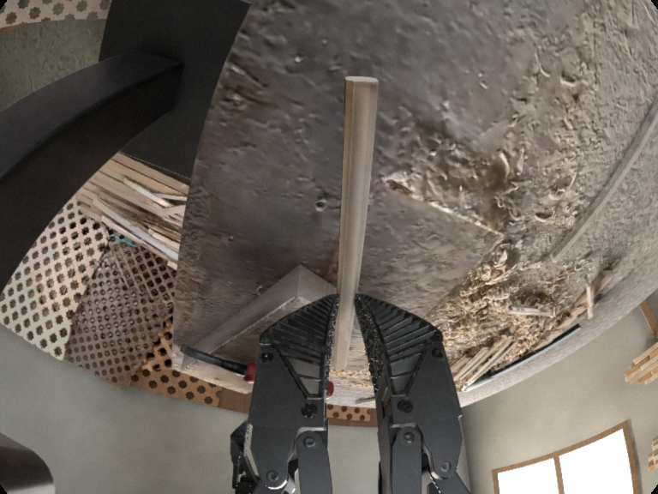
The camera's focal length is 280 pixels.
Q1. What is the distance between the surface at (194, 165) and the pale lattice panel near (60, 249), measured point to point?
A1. 145.8cm

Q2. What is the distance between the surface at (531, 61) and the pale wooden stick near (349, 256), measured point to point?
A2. 15.6cm

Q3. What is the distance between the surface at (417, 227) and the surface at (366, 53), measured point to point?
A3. 12.6cm

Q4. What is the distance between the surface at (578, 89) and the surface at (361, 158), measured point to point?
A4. 17.3cm

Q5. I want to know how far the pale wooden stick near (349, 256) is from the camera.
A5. 11.6cm

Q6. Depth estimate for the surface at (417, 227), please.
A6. 19.9cm

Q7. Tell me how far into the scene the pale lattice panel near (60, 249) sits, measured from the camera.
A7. 92.6cm

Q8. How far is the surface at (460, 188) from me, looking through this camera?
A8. 17.2cm

